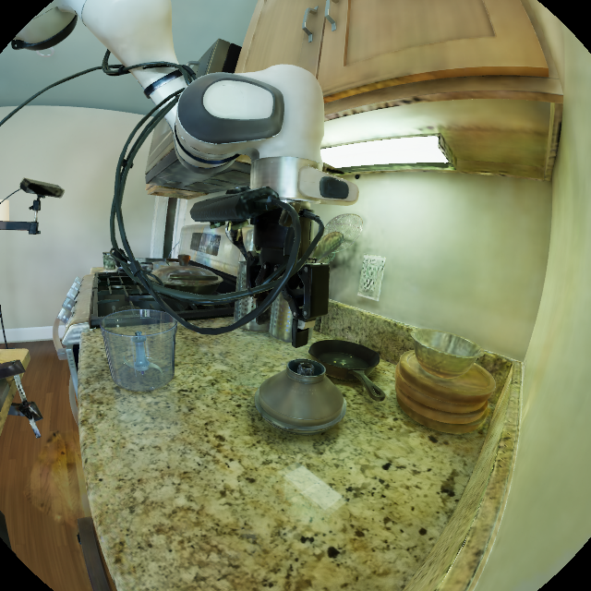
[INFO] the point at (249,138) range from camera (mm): 230
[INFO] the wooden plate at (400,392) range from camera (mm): 406
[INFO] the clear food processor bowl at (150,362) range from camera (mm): 346
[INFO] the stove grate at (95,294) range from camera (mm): 733
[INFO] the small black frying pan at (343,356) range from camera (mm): 608
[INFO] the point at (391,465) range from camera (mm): 275
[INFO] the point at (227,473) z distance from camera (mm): 243
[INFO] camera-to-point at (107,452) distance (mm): 216
